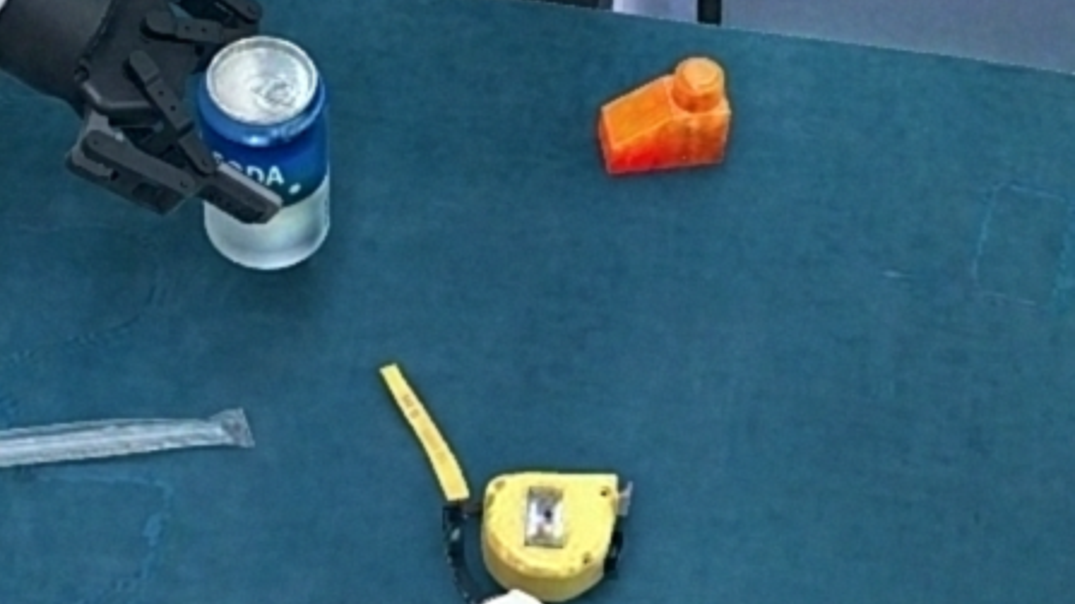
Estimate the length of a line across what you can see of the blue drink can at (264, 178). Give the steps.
Actual span ~ 12.2 cm
Endpoints: (260, 36), (267, 269)
Apparent span = sqrt((267 - 260)**2 + (269 - 36)**2) = 233 px
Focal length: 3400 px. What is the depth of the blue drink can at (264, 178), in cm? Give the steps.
Depth = focal length * actual span / apparent span = 3400 * 12.2 / 233 = 178.0 cm
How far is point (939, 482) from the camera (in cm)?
169.6
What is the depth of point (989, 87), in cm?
184.6
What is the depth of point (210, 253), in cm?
179.0
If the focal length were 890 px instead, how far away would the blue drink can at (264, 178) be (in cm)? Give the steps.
Depth = focal length * actual span / apparent span = 890 * 12.2 / 233 = 46.6 cm
